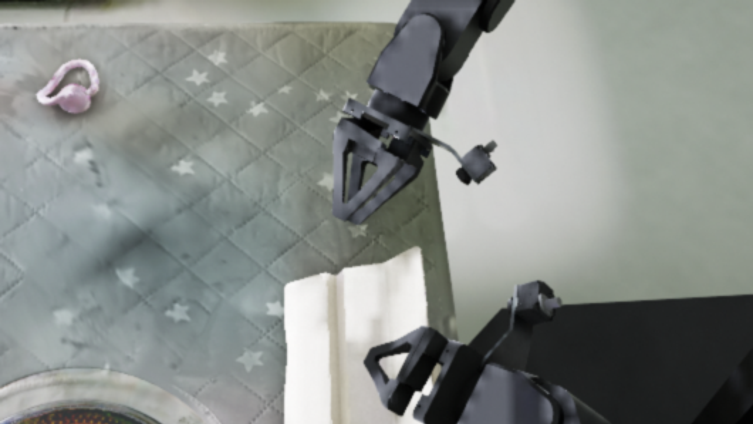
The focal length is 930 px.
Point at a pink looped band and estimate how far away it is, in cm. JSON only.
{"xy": [71, 101], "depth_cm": 97.1}
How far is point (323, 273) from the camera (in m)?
0.867
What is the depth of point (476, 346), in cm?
131.2
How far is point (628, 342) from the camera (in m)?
1.334
